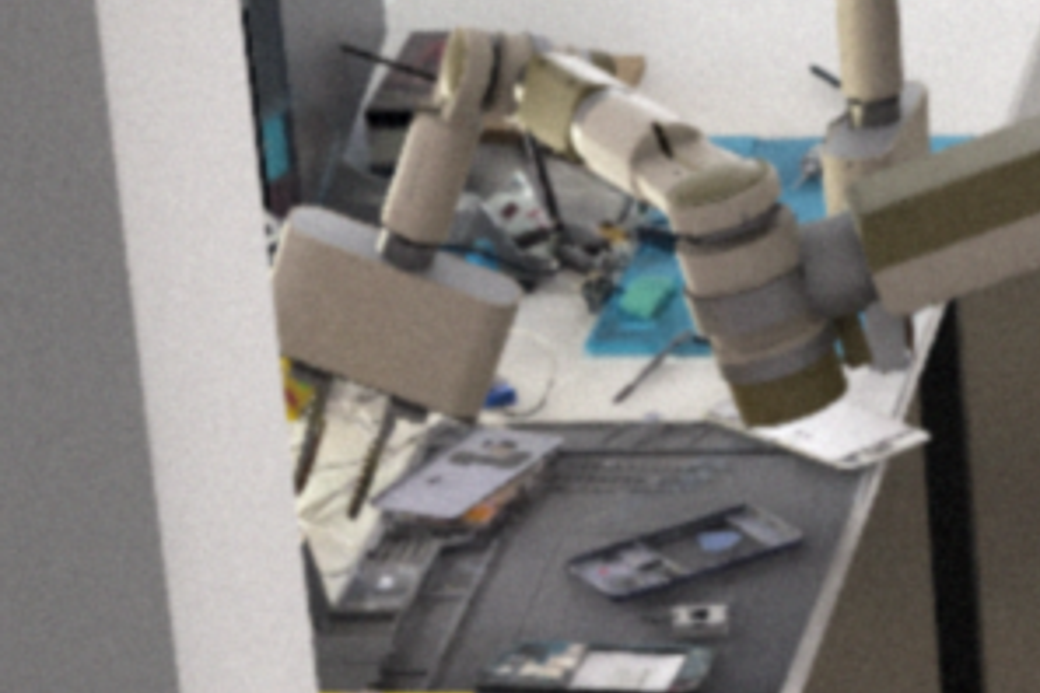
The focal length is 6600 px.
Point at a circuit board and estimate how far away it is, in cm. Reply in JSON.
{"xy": [639, 663], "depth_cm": 409.7}
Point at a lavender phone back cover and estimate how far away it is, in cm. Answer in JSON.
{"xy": [467, 467], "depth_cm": 437.6}
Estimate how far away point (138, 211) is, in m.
3.004
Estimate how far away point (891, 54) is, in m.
4.394
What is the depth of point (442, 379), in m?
4.083
